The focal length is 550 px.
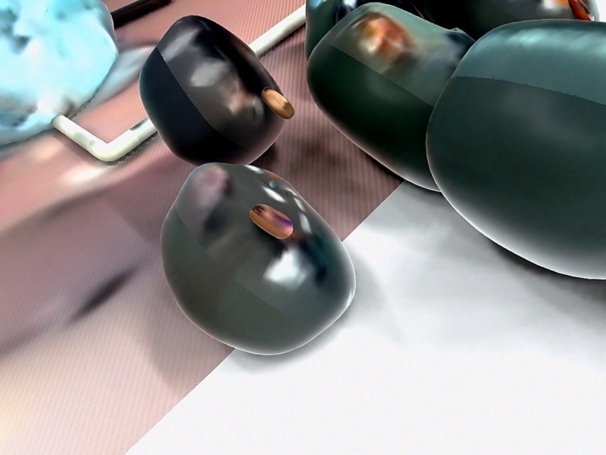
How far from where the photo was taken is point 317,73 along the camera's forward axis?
18.78 inches

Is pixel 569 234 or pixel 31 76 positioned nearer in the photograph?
pixel 569 234

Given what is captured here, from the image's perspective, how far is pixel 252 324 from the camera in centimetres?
37.6

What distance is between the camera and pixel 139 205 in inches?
24.16

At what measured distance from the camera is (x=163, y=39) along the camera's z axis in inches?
20.32

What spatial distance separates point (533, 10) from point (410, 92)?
198 millimetres

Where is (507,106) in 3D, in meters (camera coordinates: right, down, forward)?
(0.109, -0.065, 0.293)

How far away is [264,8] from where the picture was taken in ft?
2.885

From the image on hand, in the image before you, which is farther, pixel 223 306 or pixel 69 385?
pixel 69 385

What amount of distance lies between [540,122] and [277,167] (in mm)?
339

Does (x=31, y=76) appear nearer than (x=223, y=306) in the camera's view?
No

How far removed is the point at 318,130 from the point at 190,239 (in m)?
0.260

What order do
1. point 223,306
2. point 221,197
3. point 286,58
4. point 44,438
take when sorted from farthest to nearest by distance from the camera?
point 286,58, point 44,438, point 221,197, point 223,306

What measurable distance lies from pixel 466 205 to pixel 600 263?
0.083 meters

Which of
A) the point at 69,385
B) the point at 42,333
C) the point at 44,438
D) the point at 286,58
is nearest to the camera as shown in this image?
the point at 44,438

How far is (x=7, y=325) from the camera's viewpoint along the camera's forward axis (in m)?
0.542

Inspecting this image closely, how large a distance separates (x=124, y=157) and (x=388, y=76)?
0.397m

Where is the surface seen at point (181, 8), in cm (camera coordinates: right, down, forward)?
(-21.8, -39.4, 98.8)

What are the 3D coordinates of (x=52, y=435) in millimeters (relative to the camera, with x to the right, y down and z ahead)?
(-199, 165, 435)

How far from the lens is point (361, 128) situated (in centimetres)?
44.6

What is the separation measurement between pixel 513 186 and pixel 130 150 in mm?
522

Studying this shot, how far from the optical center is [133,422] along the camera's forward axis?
0.421 m

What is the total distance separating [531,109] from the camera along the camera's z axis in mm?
284
